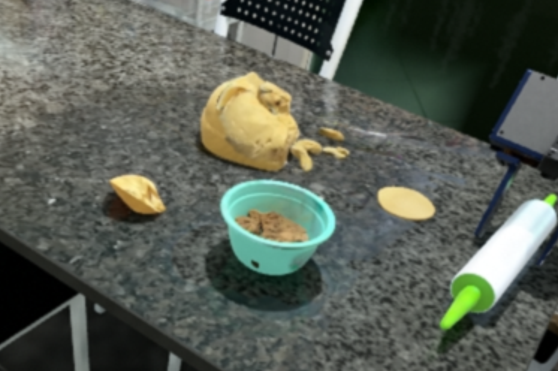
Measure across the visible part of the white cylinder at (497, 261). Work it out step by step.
Physical size ≈ 4.6 cm
Opposite edges: (481, 248), (516, 276)
Size in pixels = √((516 - 481)² + (276 - 248)²) = 45 px
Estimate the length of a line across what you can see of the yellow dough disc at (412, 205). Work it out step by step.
Physical size ≈ 7.6 cm
Opposite edges: (377, 196), (435, 211)
Size in pixels = √((435 - 377)² + (211 - 196)²) = 60 px
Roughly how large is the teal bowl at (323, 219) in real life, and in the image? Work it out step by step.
Physical size ≈ 11.2 cm
Opposite edges: (233, 187), (310, 257)
Size in pixels = √((310 - 233)² + (257 - 187)²) = 104 px
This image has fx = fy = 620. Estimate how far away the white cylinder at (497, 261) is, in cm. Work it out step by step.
Depth = focal length · physical size / size in pixels = 620 · 4.6 / 45 = 63.4 cm
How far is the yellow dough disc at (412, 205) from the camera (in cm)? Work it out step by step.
Depth = focal length · physical size / size in pixels = 620 · 7.6 / 60 = 78.5 cm
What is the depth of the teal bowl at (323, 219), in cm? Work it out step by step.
Depth = focal length · physical size / size in pixels = 620 · 11.2 / 104 = 66.8 cm
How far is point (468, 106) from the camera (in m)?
2.209
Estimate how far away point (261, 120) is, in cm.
79.1
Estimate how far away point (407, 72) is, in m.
2.273
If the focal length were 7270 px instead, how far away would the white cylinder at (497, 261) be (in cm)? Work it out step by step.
Depth = focal length · physical size / size in pixels = 7270 · 4.6 / 45 = 743.2 cm
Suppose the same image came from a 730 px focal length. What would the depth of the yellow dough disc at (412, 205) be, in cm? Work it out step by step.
Depth = focal length · physical size / size in pixels = 730 · 7.6 / 60 = 92.5 cm
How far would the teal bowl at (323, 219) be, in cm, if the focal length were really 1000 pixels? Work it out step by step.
Depth = focal length · physical size / size in pixels = 1000 · 11.2 / 104 = 107.7 cm
